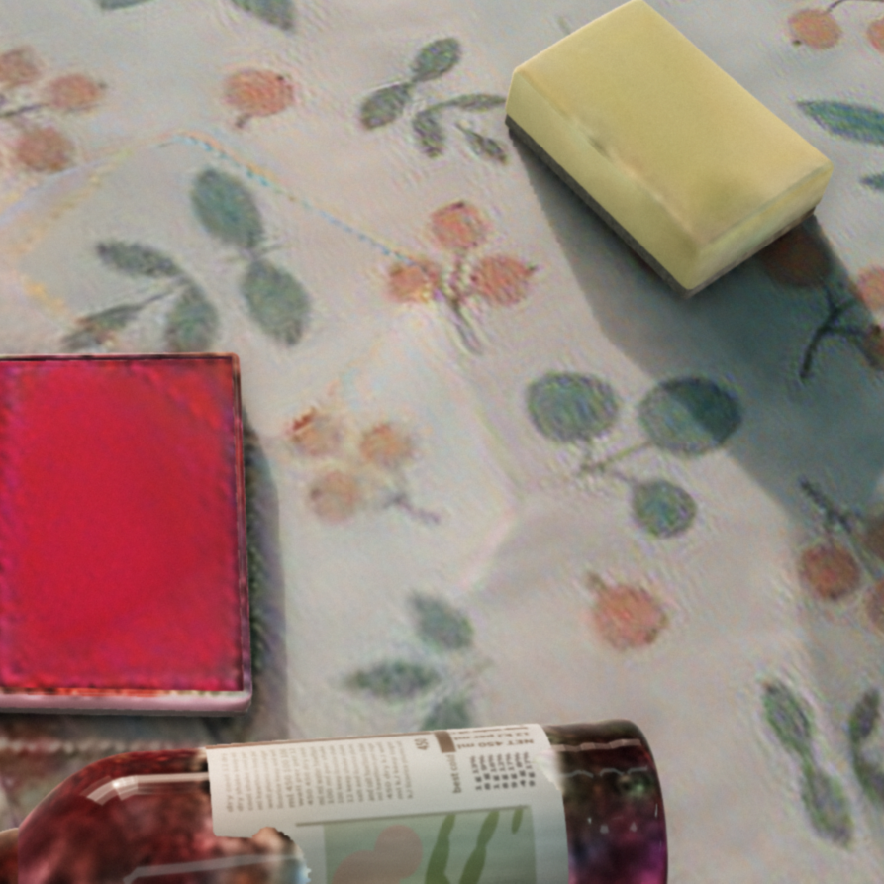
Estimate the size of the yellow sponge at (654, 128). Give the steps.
Real span ≈ 10.3 cm
Edge pixels: (562, 38), (770, 243)
Apparent span = √((770 - 562)² + (243 - 38)²) = 292 px
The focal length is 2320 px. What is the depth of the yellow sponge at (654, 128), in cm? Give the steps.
Distance = focal length × real span / apparent span = 2320 × 10.3 / 292 = 81.8 cm
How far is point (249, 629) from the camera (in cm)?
70.3
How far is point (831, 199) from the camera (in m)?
0.84
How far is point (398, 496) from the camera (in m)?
0.74
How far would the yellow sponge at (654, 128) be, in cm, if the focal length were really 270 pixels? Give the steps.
Distance = focal length × real span / apparent span = 270 × 10.3 / 292 = 9.5 cm
